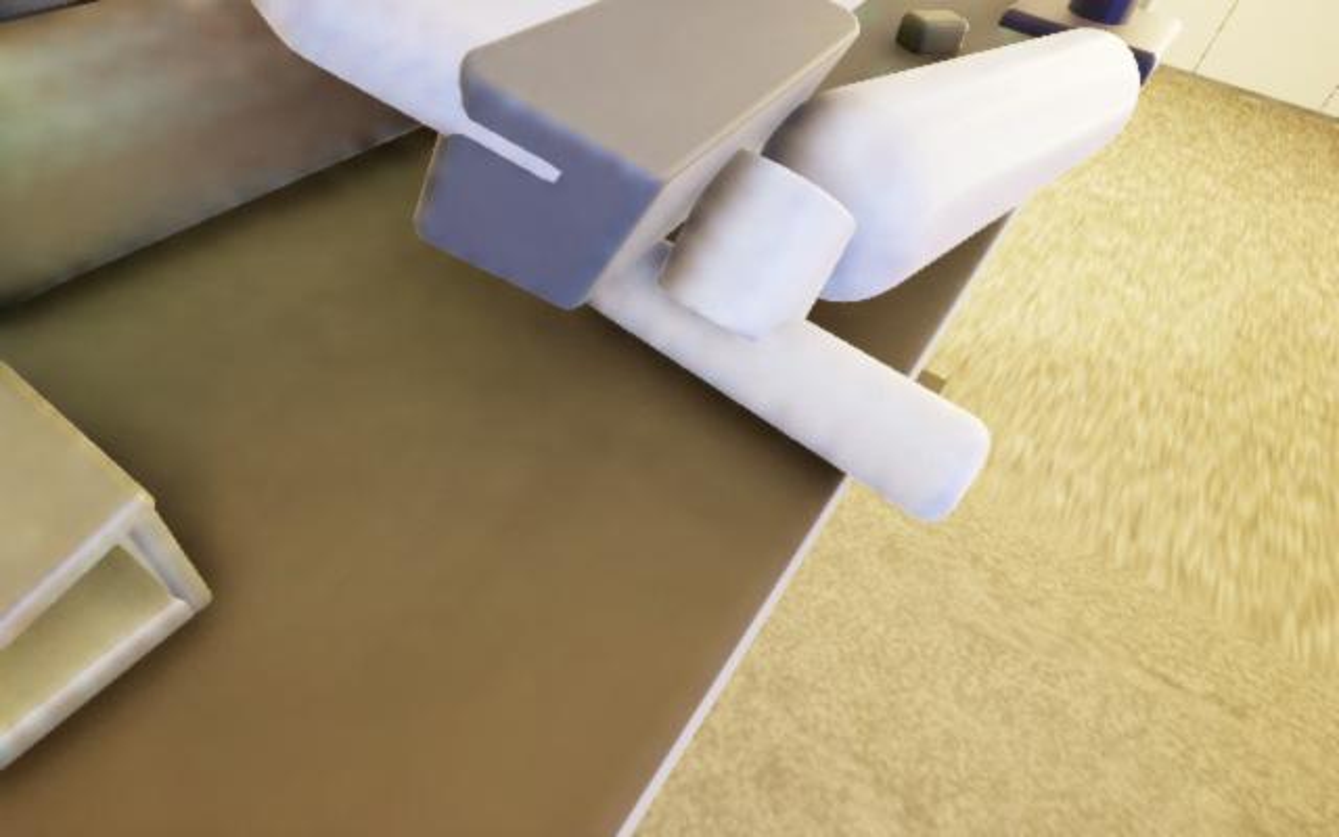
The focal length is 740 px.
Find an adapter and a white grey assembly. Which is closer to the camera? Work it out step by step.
Adapter: at (944, 36), depth ~ 23.6 cm
White grey assembly: at (630, 147), depth ~ 7.8 cm
Depths: 7.8 < 23.6
Closer to the camera: white grey assembly
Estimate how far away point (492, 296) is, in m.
0.126
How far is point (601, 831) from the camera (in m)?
0.072
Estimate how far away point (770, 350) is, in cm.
10.3
